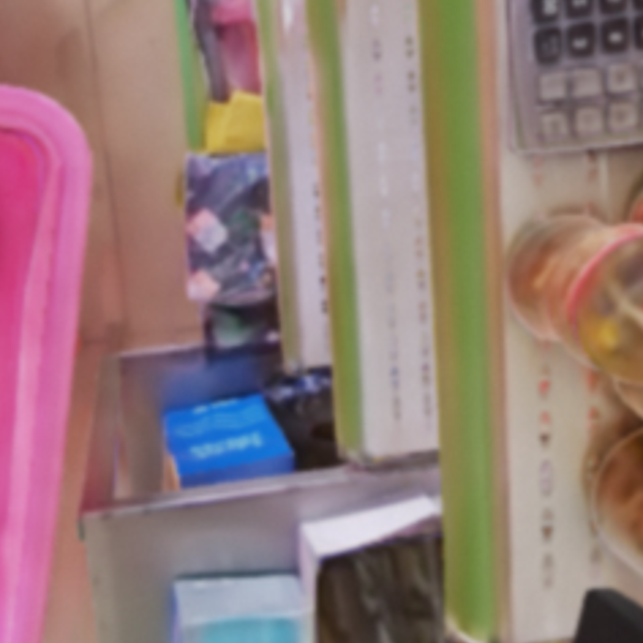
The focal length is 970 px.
(1) The spot at pixel (254, 540) further away than the spot at pixel (85, 418)? Return a boolean.
Solution: false
(2) From this vantage point, how far off is the spot at pixel (625, 363)? Use a full sentence.
Solution: The distance from the camera to the spot at pixel (625, 363) comes out to 39.4 cm.
(3) Depth to the spot at pixel (434, 600), please. Use a full sentence.
Solution: Measured from the camera, the spot at pixel (434, 600) is 78.6 cm away.
(4) How far does the spot at pixel (129, 102) lie from the point of view of this shot? Use a full sentence.
Solution: The spot at pixel (129, 102) lies at roughly 139.6 cm from the camera.
(5) Along the viewing direction, how far away is the spot at pixel (132, 311)? Use a full sentence.
Solution: The spot at pixel (132, 311) is at a depth of 146.1 cm.
(6) How much distance separates the camera from the spot at pixel (529, 393)? Use a full sentence.
Solution: The camera depth at the spot at pixel (529, 393) is 47.5 cm.
(7) Could you tell me how far apart the spot at pixel (254, 540) and the spot at pixel (129, 102) really are? Use a full sentence.
Solution: The vector from the spot at pixel (254, 540) to the spot at pixel (129, 102) has a length of 83.2 cm.
